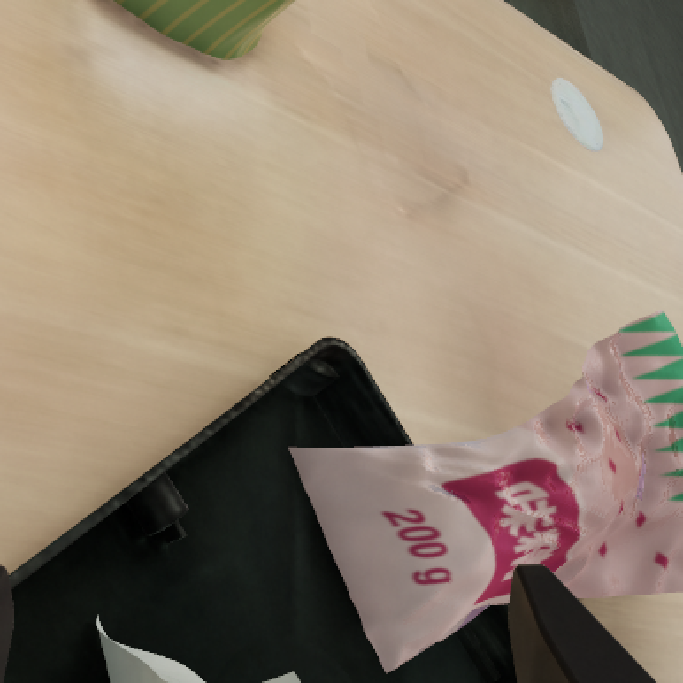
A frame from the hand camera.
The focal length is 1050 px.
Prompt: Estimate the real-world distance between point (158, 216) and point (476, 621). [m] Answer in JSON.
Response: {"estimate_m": 0.260}

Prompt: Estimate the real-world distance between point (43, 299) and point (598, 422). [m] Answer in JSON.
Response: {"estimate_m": 0.235}

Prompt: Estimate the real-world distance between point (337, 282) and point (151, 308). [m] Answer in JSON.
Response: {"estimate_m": 0.144}

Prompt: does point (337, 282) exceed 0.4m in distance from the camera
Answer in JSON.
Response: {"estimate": true}

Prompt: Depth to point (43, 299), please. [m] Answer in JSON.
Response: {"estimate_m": 0.448}

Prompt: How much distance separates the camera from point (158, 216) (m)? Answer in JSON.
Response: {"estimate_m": 0.518}

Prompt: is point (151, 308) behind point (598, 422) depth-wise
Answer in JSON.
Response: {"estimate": true}

